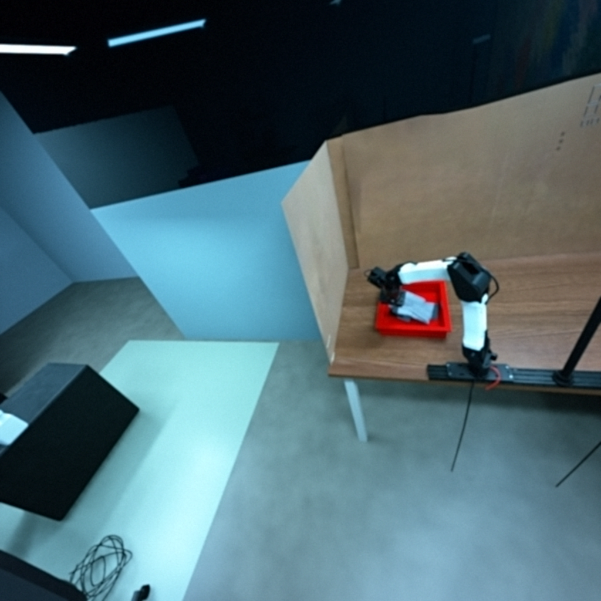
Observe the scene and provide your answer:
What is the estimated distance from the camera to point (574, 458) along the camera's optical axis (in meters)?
1.334

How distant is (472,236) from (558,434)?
1146 millimetres

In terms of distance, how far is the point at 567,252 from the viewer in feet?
4.423

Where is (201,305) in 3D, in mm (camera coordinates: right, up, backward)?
(-906, -45, -2438)

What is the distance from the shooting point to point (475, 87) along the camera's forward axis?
109.3 centimetres

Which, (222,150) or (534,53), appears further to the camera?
(222,150)

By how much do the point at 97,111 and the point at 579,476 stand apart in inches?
123.56

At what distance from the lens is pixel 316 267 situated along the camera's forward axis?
3.406 ft

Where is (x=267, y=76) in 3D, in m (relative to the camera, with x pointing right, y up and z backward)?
(-0.152, 1.029, -1.227)

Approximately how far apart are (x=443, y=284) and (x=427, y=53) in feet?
3.130

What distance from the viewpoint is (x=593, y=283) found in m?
1.174

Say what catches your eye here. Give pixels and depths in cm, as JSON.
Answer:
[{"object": "folded cloth", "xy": [426, 310], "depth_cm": 125.0}]

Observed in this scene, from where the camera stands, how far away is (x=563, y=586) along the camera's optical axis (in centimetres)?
105.0

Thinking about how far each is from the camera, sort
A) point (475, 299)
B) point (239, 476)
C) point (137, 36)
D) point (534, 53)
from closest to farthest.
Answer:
point (475, 299) → point (534, 53) → point (137, 36) → point (239, 476)

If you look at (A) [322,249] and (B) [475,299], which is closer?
(B) [475,299]

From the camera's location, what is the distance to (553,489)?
1.267 meters

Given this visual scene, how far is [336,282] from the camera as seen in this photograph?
1373 mm

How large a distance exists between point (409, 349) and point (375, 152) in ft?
3.042
